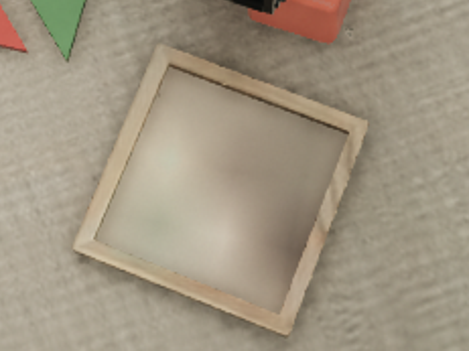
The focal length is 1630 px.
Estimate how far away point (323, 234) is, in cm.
84.3
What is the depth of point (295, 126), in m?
0.871
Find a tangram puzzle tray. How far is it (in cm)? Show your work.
Location: (187, 165)
Endpoints: (113, 147), (328, 230)
Span in the image = sqrt((328 - 113)**2 + (230 - 147)**2) = 230 px
Physical span ~ 12.1 cm
Depth = focal length * physical span / span in the image = 1630 * 12.1 / 230 = 85.8 cm
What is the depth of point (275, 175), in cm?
86.2
